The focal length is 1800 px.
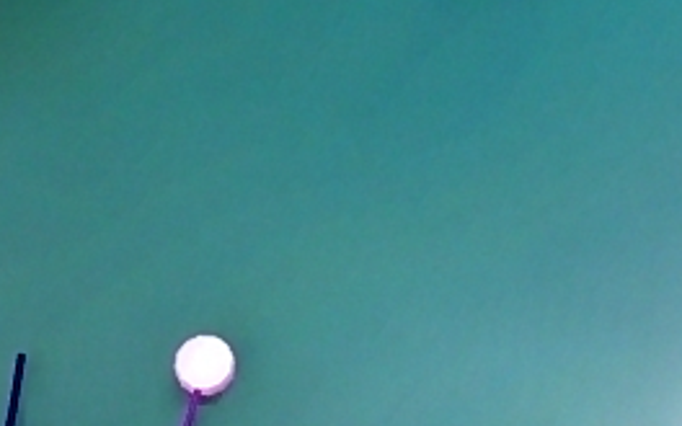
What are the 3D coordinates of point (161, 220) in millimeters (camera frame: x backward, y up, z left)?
(-153, -1, 15)

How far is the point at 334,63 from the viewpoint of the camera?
0.16m

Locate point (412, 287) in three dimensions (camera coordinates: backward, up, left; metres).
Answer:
(-0.149, -0.006, -0.006)

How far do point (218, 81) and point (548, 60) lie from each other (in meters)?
0.03

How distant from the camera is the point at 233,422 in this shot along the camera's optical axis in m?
0.14

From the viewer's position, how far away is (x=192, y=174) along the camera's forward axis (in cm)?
15.5

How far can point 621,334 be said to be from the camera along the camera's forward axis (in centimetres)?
14.7

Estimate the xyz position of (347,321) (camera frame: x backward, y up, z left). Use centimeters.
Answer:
(-14.8, -0.9, -0.1)

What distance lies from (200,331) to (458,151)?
27 millimetres

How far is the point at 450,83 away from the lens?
0.519ft

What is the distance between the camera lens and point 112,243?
0.15 meters

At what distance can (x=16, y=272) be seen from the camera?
0.497 ft

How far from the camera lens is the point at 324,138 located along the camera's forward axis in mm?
156

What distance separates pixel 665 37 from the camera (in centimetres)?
15.9
